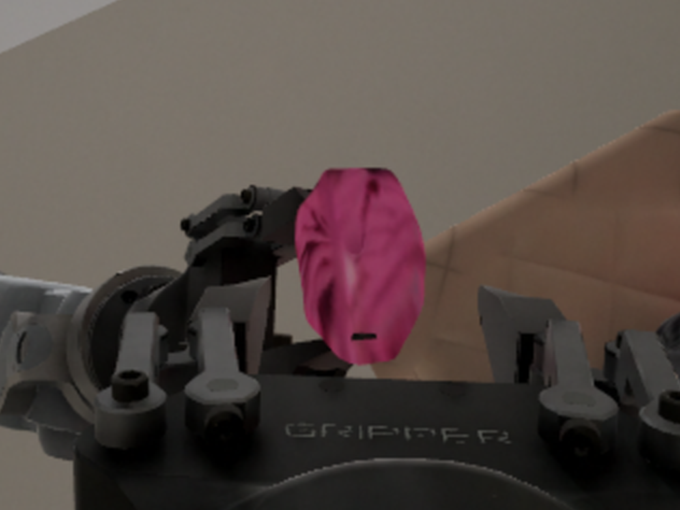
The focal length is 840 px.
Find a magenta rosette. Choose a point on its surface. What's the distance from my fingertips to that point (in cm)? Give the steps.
Where the fingertips would meet: pixel (372, 286), depth ≈ 23.5 cm
Magenta rosette: pixel (360, 287), depth ≈ 24.5 cm
Ahead = object depth - fingertip depth = 24.5 - 23.5 = 1.0 cm
Right of the fingertips ≈ -0.3 cm
Down from the fingertips ≈ 0.2 cm
Straight-line distance = √(ahead² + right² + down²) = √(1.0² + (-0.3)² + 0.2²) = 1.1 cm
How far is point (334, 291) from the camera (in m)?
0.24
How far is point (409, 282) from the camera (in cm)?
24.7
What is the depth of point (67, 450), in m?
0.47
